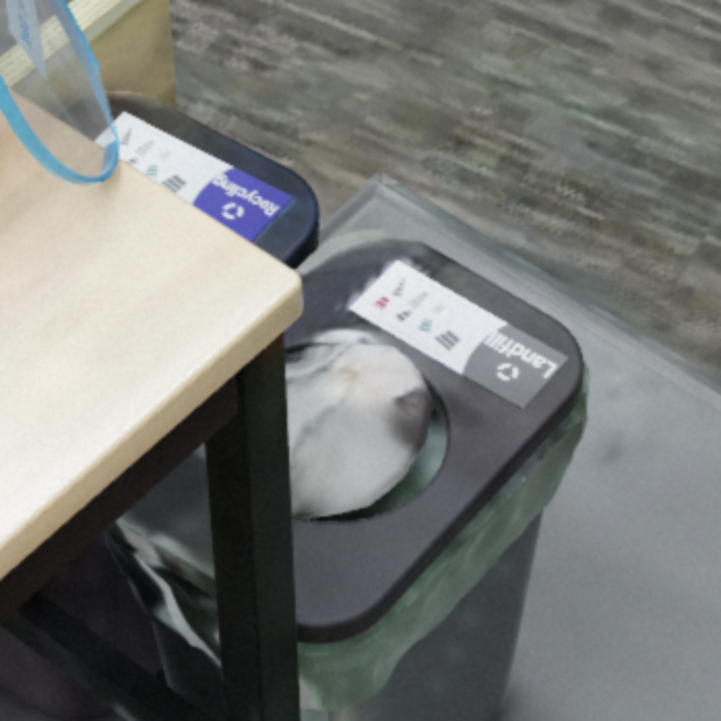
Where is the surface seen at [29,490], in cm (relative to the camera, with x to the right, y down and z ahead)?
(-23.7, 9.3, 247.8)

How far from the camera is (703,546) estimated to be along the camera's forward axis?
3.648 m

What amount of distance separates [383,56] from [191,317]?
61.69 inches

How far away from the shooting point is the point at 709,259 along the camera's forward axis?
3902mm

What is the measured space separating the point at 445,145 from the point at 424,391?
0.940 meters

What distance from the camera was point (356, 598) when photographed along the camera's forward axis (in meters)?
2.980

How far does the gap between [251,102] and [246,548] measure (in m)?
1.330

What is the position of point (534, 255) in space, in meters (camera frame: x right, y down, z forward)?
(0.196, -0.119, 3.907)

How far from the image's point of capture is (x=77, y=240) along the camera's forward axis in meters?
2.632

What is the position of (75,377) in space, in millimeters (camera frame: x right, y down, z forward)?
(-210, 12, 2546)

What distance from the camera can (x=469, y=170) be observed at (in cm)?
399.0

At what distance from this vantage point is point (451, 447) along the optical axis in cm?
308.4

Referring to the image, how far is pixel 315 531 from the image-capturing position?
9.927 ft

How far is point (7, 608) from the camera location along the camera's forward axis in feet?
8.326

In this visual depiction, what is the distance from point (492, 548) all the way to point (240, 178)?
0.438m

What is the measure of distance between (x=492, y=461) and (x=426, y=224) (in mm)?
896

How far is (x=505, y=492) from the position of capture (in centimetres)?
309.6

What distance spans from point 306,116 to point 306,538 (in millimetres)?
1115
